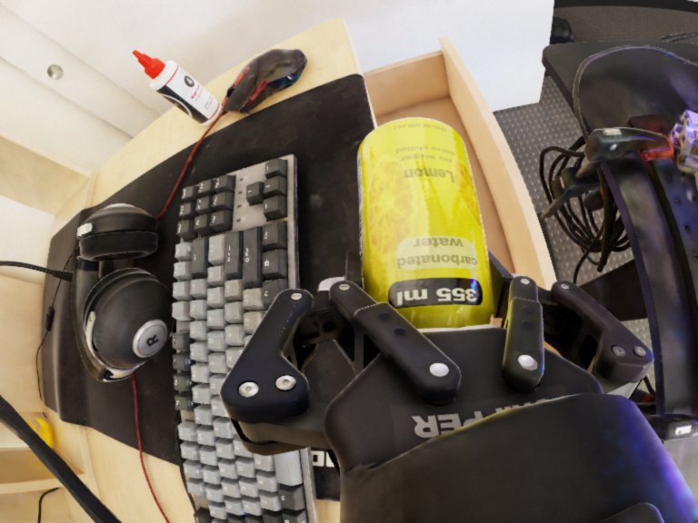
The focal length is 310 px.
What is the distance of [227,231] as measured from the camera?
271 mm

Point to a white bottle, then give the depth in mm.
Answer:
[188,96], 313 mm

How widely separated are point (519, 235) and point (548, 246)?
64.1 centimetres

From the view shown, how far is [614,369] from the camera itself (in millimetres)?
70

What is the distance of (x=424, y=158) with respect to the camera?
139 millimetres

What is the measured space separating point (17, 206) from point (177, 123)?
59.6 cm

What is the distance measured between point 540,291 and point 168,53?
0.910 meters

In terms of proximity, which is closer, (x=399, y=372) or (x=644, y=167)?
(x=399, y=372)

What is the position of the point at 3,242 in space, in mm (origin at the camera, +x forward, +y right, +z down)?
(424, -845, -45)

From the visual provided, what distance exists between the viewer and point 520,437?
35 mm

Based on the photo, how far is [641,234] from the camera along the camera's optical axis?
18.9 centimetres

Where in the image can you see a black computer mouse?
(278, 76)

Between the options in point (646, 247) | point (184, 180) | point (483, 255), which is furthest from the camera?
point (184, 180)

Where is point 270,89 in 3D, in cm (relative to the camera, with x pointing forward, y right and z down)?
(32.1, -9.2, -20.2)

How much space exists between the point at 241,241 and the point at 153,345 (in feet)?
0.458

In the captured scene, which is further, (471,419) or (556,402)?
(471,419)

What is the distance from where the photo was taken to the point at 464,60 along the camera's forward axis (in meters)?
0.766

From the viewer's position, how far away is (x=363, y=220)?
15.2 centimetres

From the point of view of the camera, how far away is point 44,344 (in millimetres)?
442
